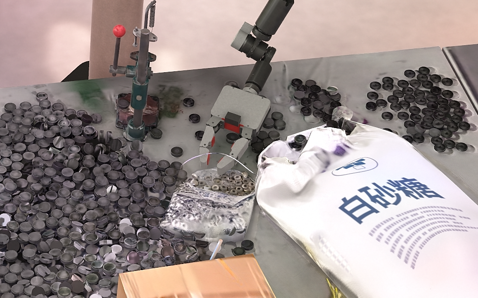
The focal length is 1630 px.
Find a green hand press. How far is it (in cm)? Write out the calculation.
Pixel: (145, 116)
Edges: (109, 72), (153, 70)
Apparent span = √((153 - 109)² + (72 - 70)²) = 44 px
Physical span ≈ 12.2 cm
Distance from the camera = focal length × physical span / apparent span = 1630 × 12.2 / 44 = 452.0 cm
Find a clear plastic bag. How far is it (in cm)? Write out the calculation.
Pixel: (219, 202)
Edges: (175, 186), (252, 212)
Apparent span = √((252 - 175)² + (212 - 186)²) = 81 px
Physical span ≈ 22.4 cm
Distance from the camera = focal length × physical span / apparent span = 1630 × 22.4 / 81 = 450.8 cm
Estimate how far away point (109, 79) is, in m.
4.793
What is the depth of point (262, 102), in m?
4.597
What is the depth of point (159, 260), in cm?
424.1
